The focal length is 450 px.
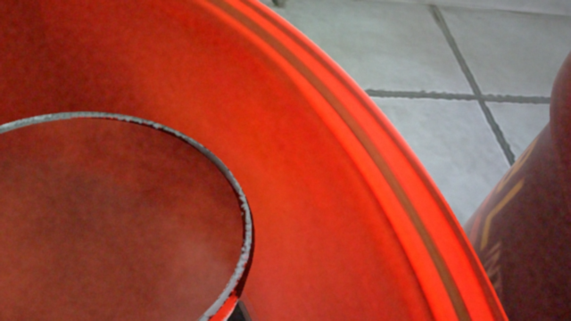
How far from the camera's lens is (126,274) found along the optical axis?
11.3 centimetres

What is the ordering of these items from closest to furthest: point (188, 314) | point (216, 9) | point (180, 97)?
point (188, 314)
point (216, 9)
point (180, 97)

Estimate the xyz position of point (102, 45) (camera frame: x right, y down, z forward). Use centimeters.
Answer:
(-6.5, -4.1, 16.0)

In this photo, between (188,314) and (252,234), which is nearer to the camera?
(188,314)

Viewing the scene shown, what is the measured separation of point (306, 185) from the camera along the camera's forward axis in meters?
0.129

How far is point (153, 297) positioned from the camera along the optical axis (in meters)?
0.111

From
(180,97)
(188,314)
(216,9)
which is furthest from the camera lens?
(180,97)

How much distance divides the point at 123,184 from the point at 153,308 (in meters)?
0.041

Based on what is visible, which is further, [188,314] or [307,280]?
[307,280]

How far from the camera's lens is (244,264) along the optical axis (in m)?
0.125

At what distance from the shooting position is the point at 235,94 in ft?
0.454

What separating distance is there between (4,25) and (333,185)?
0.447ft

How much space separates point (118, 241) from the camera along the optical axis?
4.70 inches

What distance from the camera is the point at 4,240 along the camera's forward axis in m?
0.111

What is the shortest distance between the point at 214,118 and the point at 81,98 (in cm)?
6.7

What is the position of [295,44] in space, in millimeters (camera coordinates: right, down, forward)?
(3, -33, 129)

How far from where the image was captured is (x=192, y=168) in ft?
0.484

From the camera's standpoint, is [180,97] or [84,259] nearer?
[84,259]

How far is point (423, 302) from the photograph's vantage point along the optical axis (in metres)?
0.098

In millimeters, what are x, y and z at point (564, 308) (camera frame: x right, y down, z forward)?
(67, 36, 108)

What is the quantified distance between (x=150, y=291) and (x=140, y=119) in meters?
0.069

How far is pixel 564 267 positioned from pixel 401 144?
49mm

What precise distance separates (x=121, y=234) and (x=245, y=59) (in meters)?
0.060
